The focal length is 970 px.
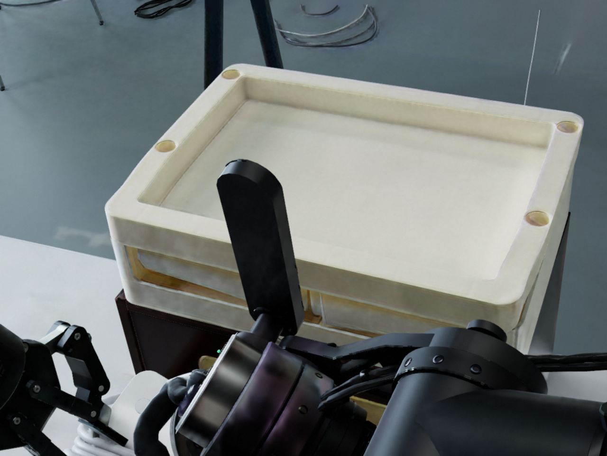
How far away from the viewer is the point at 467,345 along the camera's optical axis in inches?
14.51

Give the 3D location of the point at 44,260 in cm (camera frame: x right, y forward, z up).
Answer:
(-33.0, 123.8, -4.1)

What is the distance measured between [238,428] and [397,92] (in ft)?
1.82

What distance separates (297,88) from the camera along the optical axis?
923mm

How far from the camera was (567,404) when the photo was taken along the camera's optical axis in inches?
13.16

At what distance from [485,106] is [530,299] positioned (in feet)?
0.72

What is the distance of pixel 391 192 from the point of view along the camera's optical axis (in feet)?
2.70

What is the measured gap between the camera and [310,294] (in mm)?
783

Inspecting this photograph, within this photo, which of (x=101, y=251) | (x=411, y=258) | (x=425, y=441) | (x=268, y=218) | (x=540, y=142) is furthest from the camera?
(x=101, y=251)

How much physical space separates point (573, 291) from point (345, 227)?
1508mm

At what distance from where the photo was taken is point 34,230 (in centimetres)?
250.0

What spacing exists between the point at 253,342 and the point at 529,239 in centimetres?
35.4

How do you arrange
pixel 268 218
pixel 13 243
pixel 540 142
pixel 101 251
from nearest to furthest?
pixel 268 218 < pixel 540 142 < pixel 13 243 < pixel 101 251

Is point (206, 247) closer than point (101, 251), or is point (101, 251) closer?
point (206, 247)

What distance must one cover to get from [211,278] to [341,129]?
199mm

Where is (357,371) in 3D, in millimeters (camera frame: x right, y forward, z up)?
(23, 419, -62)

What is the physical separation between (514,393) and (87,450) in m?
0.47

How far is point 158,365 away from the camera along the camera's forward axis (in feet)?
2.95

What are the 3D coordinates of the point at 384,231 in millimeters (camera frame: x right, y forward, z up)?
(65, 784, -2)

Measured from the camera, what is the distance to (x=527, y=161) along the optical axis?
2.765 feet

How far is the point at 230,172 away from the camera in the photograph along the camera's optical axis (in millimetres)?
374

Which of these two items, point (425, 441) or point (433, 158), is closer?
point (425, 441)

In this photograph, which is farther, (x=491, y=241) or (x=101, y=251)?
(x=101, y=251)
